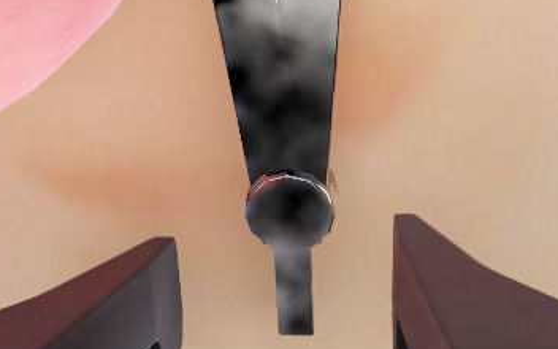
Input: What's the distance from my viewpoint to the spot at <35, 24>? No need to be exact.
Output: 9 centimeters from the camera.
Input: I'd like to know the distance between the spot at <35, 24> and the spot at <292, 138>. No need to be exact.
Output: About 6 centimeters.
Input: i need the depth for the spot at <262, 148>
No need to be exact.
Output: It's about 14 centimeters away.
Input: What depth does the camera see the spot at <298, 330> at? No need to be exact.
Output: Roughly 15 centimeters.
